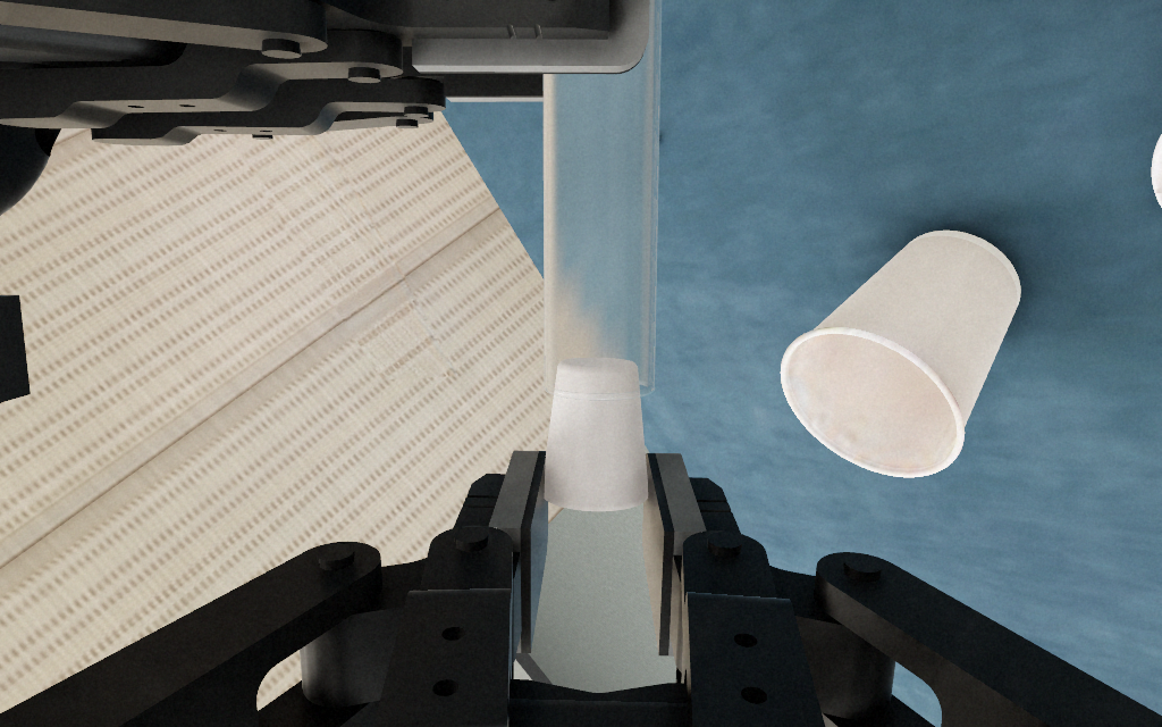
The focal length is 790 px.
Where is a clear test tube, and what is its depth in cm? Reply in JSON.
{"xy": [599, 128], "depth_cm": 13.3}
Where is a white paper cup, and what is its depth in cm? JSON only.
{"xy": [858, 376], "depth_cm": 35.5}
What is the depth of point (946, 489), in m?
0.439
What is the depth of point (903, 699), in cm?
61.7
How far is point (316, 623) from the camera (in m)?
0.099
